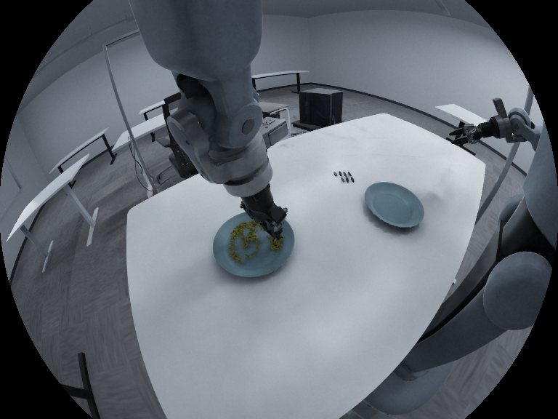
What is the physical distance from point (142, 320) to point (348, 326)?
1.395 feet

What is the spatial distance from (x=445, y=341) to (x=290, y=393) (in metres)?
0.395

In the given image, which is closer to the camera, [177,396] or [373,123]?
[177,396]

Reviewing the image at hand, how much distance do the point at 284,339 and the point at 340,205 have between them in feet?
1.178

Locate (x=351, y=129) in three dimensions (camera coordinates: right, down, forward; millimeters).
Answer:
(373, -411, 890)

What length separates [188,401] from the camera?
0.187 metres

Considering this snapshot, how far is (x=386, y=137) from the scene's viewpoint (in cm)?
82.3

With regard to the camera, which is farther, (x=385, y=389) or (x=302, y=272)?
(x=385, y=389)

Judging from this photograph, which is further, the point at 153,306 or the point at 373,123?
the point at 373,123

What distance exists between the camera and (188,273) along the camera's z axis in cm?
38.8

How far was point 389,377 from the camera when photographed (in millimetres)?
457

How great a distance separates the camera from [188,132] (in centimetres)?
15.5

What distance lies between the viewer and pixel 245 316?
31.5cm

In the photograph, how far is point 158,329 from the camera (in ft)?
0.943

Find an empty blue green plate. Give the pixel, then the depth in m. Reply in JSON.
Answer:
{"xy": [389, 196], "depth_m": 0.506}

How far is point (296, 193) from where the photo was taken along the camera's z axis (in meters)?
0.552

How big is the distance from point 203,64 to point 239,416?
17.25 inches

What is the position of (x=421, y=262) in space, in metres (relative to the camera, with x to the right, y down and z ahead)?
(0.328, 0.123, 0.346)
